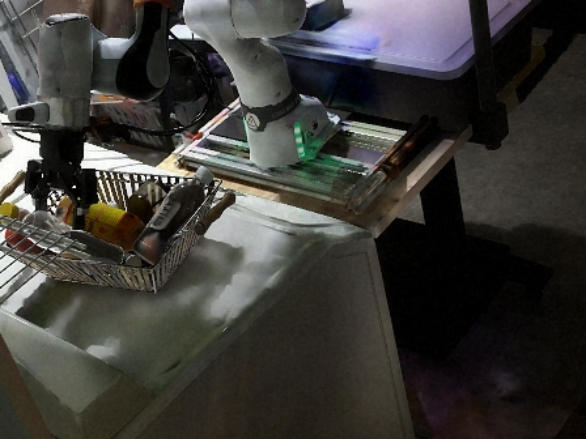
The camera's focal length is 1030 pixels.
spatial distance the slatted basket at (161,275) to pixel (123,156)	2.1 feet
the slatted basket at (161,275) camera distance	5.6 feet
camera-to-pixel (241,48) distance	6.7 feet
viewer distance to pixel (123,156)	7.5 feet
camera depth of pixel (415,323)	8.5 feet
